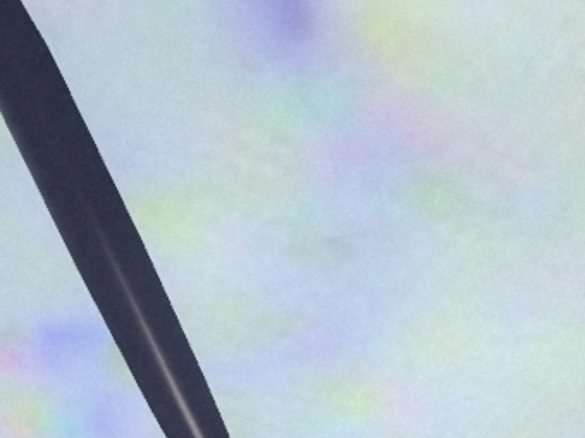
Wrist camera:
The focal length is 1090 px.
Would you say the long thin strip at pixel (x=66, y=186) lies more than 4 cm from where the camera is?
Yes
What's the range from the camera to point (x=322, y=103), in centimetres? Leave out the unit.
9.3
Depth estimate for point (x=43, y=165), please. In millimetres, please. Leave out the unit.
89
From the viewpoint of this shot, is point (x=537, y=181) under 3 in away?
No
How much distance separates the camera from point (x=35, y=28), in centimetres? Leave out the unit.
8.4
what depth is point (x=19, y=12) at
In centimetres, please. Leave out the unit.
8.3
